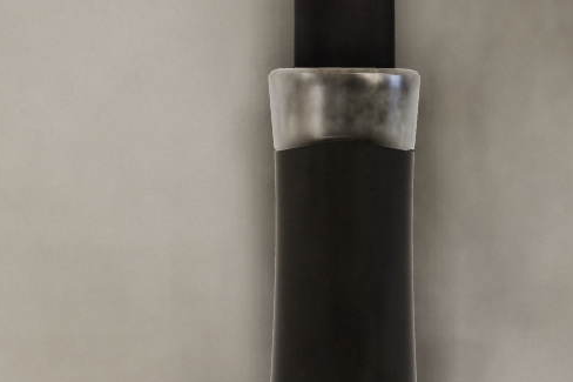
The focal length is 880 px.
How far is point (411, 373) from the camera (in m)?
0.155
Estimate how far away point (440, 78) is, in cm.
16.4
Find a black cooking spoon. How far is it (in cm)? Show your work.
Pixel: (357, 289)
Edge pixels: (273, 301), (413, 301)
Size in pixels = 413 - 273 = 140 px
True size ≈ 2.4 cm
Depth = focal length · true size / size in pixels = 880 · 2.4 / 140 = 15.1 cm
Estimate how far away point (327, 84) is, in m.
0.133
